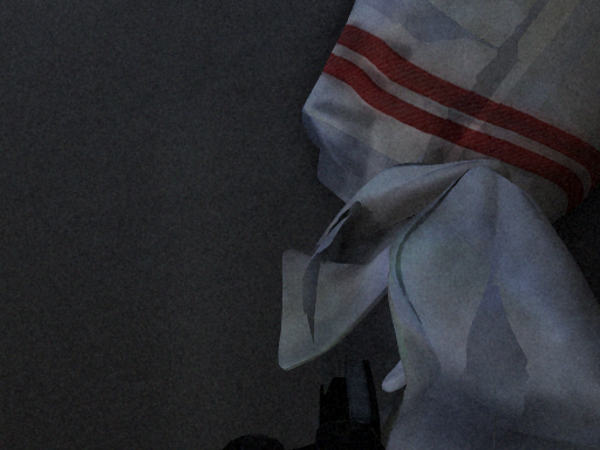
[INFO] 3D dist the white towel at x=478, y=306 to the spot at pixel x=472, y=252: 0.9 cm
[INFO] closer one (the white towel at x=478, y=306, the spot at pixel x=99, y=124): the white towel at x=478, y=306
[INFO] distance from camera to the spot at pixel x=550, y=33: 21.4 cm
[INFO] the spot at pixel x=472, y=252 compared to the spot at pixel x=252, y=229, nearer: the spot at pixel x=472, y=252
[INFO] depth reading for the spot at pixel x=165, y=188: 26.5 cm
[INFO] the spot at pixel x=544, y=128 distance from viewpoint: 21.9 cm
